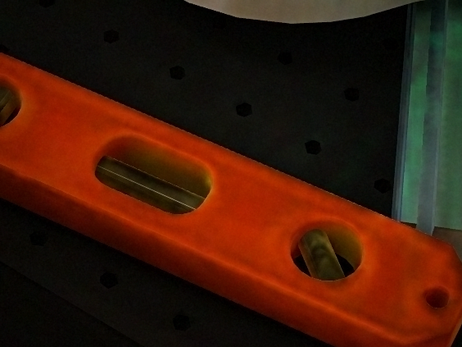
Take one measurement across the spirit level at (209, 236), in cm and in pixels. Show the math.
Physical size: about 4.1 cm
Opposite edges: (190, 282), (244, 156)
Apparent size = sqrt((244 - 190)^2 + (282 - 156)^2) = 137 px
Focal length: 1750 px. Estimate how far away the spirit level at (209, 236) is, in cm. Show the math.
Distance from the camera = focal length * physical size / apparent size = 1750 * 4.1 / 137 = 52.4 cm
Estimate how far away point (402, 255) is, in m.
0.501
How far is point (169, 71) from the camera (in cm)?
56.2
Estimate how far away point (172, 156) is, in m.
0.520
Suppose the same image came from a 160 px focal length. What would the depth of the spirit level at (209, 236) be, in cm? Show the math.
Distance from the camera = focal length * physical size / apparent size = 160 * 4.1 / 137 = 4.8 cm
